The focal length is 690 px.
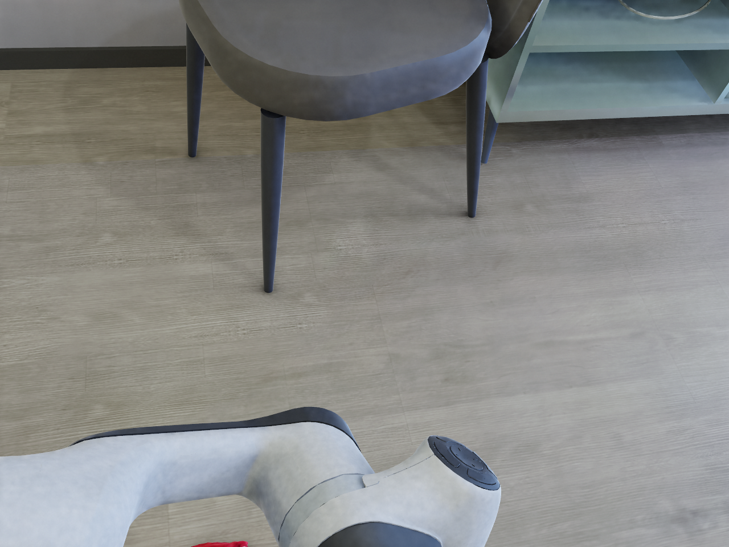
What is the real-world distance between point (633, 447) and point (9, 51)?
1.534 m

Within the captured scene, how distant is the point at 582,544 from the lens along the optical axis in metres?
1.101

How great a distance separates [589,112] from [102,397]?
44.83 inches

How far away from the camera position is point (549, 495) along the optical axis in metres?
1.142

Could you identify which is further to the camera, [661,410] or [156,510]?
[661,410]

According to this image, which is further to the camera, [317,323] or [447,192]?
[447,192]

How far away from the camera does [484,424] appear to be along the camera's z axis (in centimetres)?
120.3

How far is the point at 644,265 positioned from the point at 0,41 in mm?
1492

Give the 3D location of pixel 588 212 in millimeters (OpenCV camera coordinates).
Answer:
(501, -136, 1543)

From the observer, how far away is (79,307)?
1236 millimetres

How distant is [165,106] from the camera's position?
1.570m

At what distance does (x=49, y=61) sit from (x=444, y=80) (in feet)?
3.335

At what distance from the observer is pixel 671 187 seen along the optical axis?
163.0 cm

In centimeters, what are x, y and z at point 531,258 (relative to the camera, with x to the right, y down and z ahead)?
(34.8, -3.0, 144.1)

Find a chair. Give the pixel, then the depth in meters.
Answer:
[346,53], 0.971 meters

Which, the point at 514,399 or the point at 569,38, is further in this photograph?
the point at 569,38

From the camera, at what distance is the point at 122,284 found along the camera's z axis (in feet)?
4.190

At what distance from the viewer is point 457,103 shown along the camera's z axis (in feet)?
5.610
